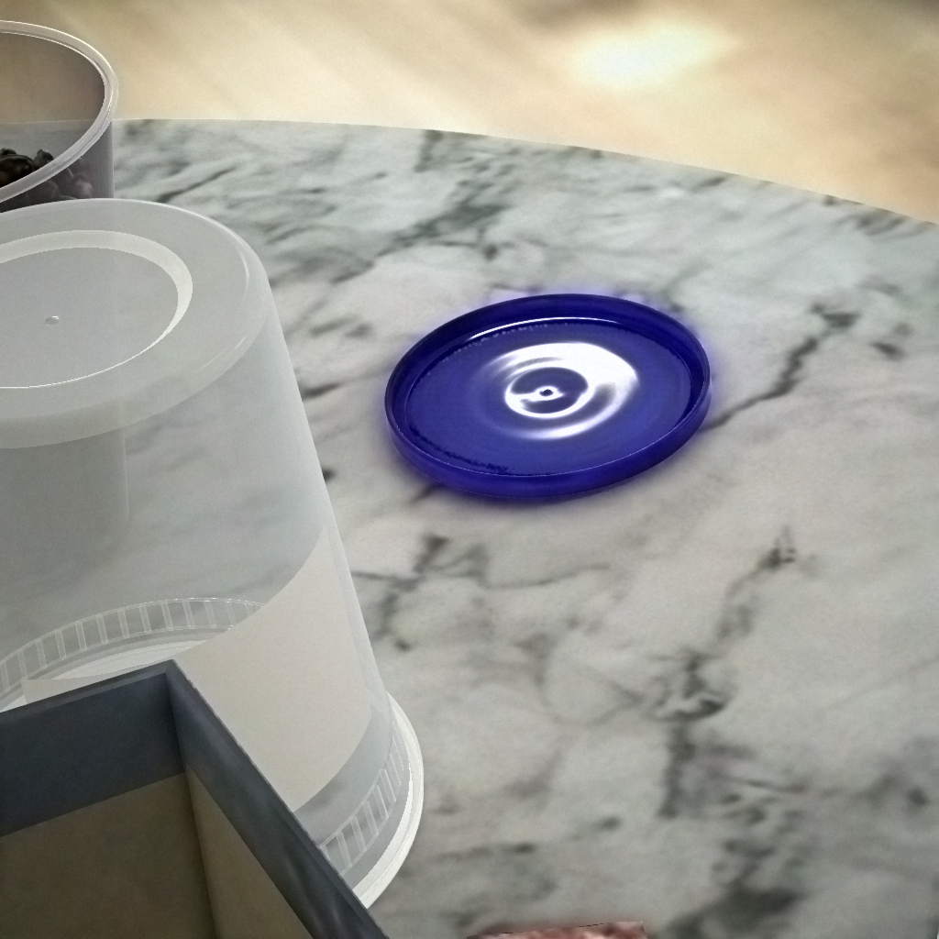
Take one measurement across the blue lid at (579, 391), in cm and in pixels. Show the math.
Real size ≈ 8.8 cm
Edges: (386, 416), (710, 375)
Apparent size = √((710 − 386)² + (416 − 375)²) = 327 px
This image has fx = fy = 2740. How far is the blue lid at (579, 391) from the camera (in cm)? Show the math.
Depth = focal length × real size ÷ apparent size = 2740 × 8.8 ÷ 327 = 73.7 cm
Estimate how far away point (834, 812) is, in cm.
60.0
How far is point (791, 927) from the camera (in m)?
0.57
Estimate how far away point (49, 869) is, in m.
0.49
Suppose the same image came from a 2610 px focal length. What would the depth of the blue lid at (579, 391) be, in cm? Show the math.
Depth = focal length × real size ÷ apparent size = 2610 × 8.8 ÷ 327 = 70.2 cm
